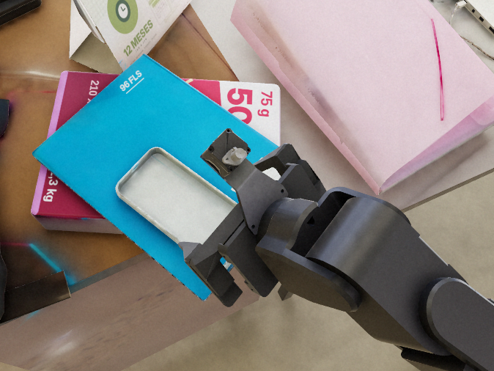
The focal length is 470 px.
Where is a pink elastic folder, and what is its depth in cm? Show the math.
Pixel: (382, 42)
Opposite edges: (304, 109), (429, 1)
Size in pixels = sqrt((429 - 304)**2 + (109 - 1)**2) = 165 px
Actual size ~ 22.3 cm
Distance = focal length * actual size / size in pixels = 470 * 22.3 / 165 = 63.5 cm
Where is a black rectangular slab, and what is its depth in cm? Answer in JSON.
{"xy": [23, 6], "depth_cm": 74.3}
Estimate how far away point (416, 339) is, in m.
0.302
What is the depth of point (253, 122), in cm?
60.5
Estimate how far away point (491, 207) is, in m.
1.424
